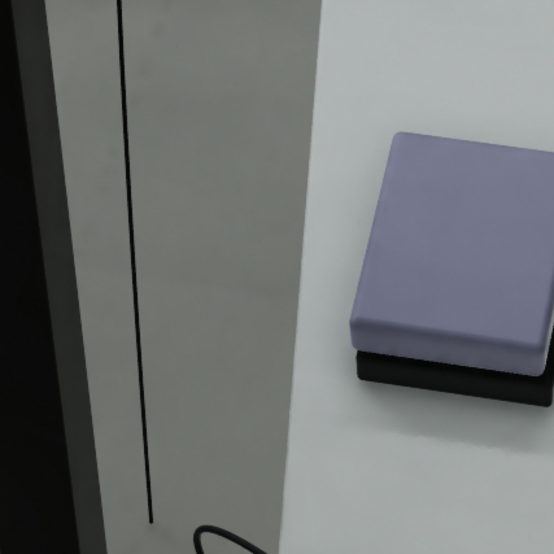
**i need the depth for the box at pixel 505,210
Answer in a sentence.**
Seen from the camera, the box at pixel 505,210 lies at a depth of 0.94 m.

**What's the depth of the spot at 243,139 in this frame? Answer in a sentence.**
The camera is separated from the spot at 243,139 by 2.02 m.

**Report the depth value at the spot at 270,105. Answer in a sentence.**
The spot at 270,105 has a depth from the camera of 2.04 m.

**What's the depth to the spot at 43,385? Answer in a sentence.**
The distance between the lens and the spot at 43,385 is 1.55 m.

